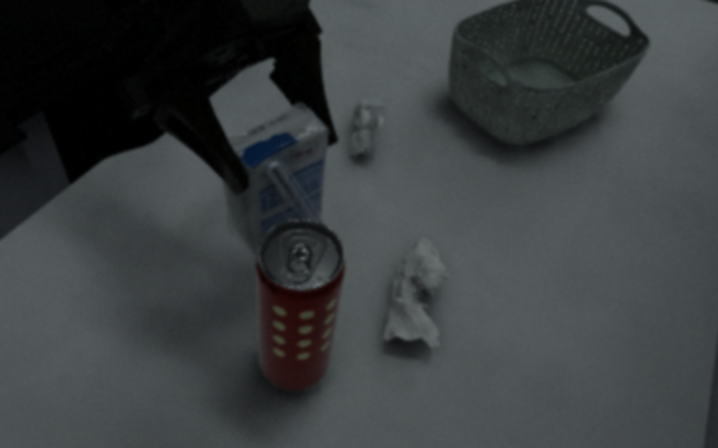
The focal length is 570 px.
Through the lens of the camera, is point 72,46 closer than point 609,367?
No

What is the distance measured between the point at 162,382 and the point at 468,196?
13.79 inches

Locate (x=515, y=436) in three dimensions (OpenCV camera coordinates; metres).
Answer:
(0.119, 0.163, 0.453)

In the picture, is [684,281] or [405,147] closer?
[684,281]

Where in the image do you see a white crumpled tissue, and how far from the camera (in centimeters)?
(405,312), 48.3 centimeters

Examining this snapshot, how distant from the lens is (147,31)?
787mm

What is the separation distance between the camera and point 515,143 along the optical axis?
665 mm

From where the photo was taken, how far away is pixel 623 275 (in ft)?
1.862

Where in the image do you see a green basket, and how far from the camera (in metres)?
(548, 86), 0.750 metres

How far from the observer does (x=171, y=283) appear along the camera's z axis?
1.648 ft

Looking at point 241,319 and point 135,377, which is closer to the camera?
point 135,377

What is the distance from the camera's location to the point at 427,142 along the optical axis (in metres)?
0.660

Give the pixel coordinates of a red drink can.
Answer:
(283,338)

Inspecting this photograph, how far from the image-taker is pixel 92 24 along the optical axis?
0.750 meters

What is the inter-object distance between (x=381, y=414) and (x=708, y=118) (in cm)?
58.8

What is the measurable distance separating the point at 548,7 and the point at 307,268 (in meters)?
0.563

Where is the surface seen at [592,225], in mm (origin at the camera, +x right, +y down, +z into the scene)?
(239, 1, 605)

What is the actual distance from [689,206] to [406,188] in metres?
0.307

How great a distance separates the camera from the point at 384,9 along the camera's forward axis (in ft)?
2.753

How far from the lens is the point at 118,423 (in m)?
0.422
